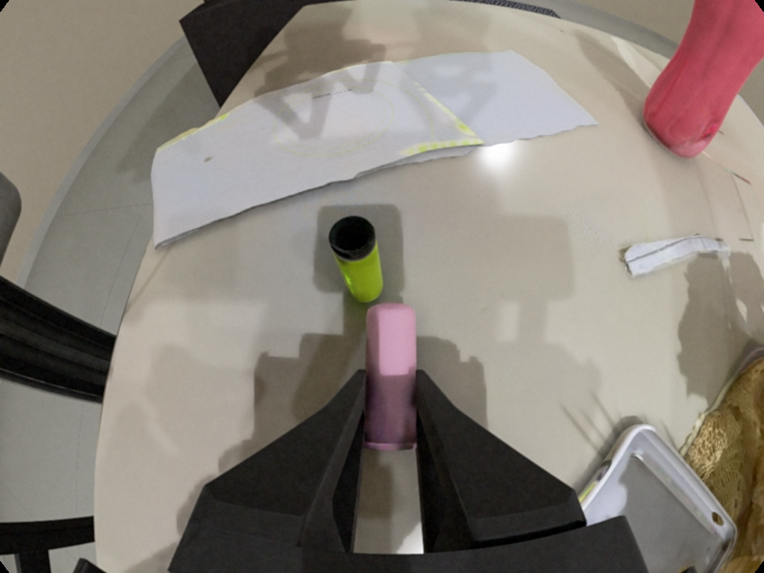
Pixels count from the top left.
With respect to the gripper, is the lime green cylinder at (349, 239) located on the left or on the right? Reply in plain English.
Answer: left
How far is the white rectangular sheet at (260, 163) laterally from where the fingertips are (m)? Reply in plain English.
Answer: 0.088 m left, more or less.
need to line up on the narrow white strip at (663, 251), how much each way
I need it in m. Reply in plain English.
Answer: Slide 0.179 m right and 0.035 m up.
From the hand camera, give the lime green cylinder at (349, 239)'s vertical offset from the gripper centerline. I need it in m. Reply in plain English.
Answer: I'd say 0.042 m up.
